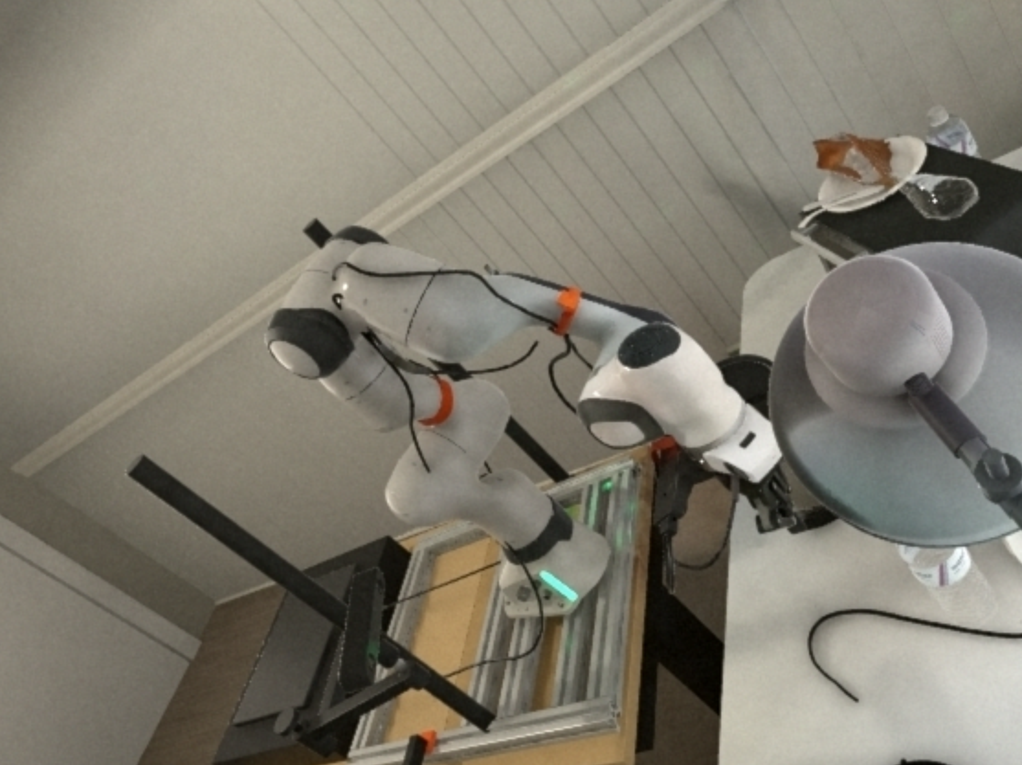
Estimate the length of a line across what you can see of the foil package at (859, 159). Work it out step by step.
Actual span ≈ 12.9 cm
Endpoints: (816, 151), (891, 165)
Span in pixels = √((891 − 816)² + (165 − 151)²) = 76 px
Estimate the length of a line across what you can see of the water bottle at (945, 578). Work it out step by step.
Actual span ≈ 6.1 cm
Endpoints: (928, 592), (972, 558)
Span in pixels = √((972 − 928)² + (592 − 558)²) = 56 px
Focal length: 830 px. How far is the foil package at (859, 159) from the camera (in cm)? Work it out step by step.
Distance from the camera = focal length × actual span / span in pixels = 830 × 12.9 / 76 = 140.9 cm
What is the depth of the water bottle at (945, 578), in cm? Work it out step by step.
Distance from the camera = focal length × actual span / span in pixels = 830 × 6.1 / 56 = 90.4 cm
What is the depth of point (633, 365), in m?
0.886
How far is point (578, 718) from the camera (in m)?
1.247
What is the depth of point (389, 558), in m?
1.867
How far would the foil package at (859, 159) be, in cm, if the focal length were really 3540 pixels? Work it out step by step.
Distance from the camera = focal length × actual span / span in pixels = 3540 × 12.9 / 76 = 600.9 cm
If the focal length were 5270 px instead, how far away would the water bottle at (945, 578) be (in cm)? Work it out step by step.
Distance from the camera = focal length × actual span / span in pixels = 5270 × 6.1 / 56 = 574.1 cm
